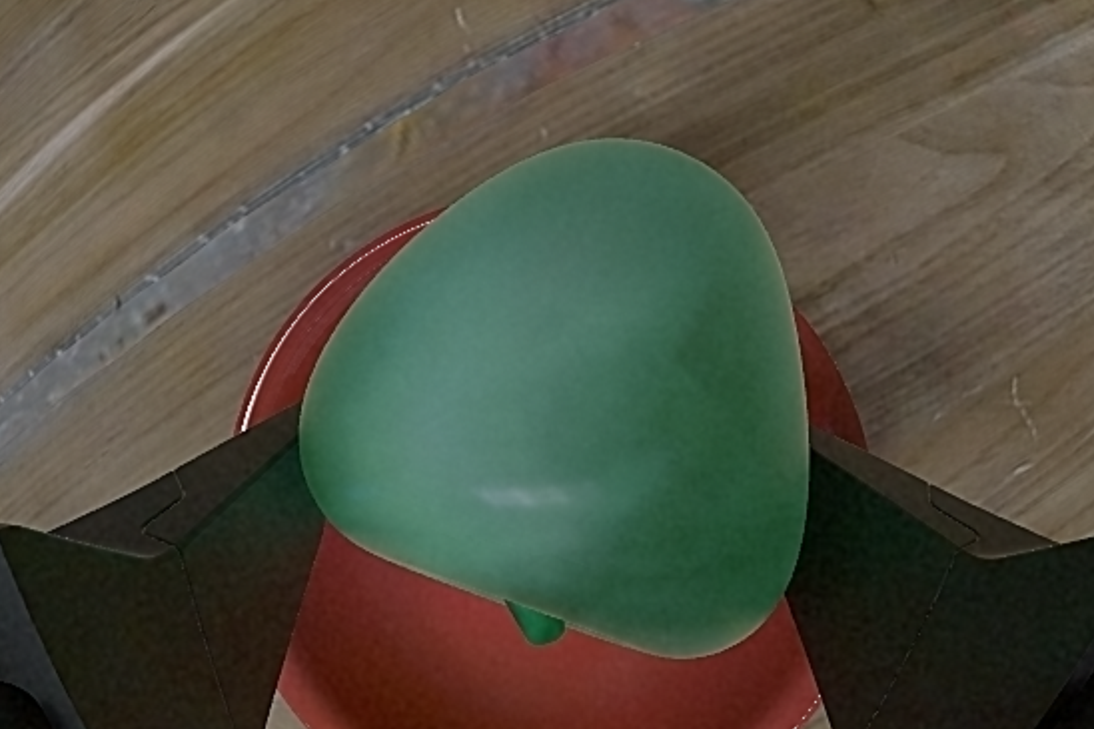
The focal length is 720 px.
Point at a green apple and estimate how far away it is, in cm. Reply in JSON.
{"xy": [551, 326], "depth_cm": 6.9}
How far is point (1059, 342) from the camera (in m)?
0.181
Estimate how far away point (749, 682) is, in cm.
16.6
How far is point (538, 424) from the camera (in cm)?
6.5
